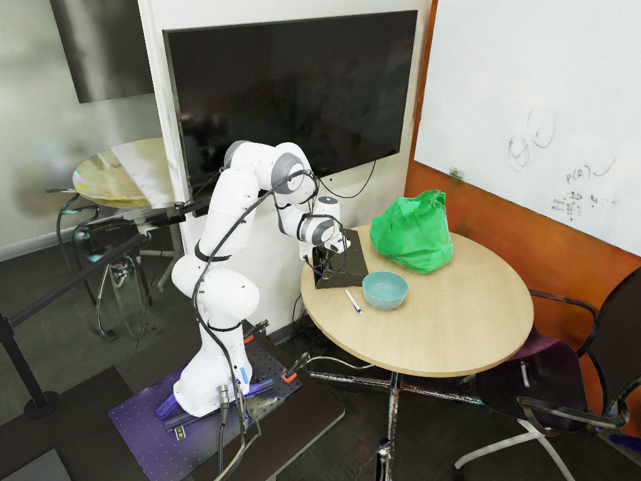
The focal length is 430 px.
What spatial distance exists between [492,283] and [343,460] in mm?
994

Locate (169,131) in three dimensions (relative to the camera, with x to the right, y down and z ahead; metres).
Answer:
(-0.543, -0.392, 1.542)

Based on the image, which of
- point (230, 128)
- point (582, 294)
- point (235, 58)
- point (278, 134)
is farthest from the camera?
point (582, 294)

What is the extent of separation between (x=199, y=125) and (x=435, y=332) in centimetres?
108.0

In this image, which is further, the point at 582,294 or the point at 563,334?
the point at 563,334

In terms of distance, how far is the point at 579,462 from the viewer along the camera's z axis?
1888 millimetres

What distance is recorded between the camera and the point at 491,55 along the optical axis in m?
1.796

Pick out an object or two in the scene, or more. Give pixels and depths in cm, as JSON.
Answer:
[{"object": "green bag", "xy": [422, 243], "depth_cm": 171.6}, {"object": "teal bowl", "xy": [380, 291], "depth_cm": 167.8}, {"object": "black chair", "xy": [608, 343], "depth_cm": 163.7}]

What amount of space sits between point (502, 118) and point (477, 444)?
145.3cm

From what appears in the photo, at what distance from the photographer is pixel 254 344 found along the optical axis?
1400mm

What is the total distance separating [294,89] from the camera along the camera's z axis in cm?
162.1

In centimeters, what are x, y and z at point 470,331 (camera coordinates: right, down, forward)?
(52.8, 32.1, 151.3)

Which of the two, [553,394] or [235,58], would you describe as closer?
[235,58]

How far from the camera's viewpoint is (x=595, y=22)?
4.811 feet

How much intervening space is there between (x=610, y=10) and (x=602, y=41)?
0.093 metres

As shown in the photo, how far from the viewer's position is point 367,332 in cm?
149.7

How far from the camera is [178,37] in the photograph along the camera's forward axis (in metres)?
1.289

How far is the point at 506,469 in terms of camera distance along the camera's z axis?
6.085ft
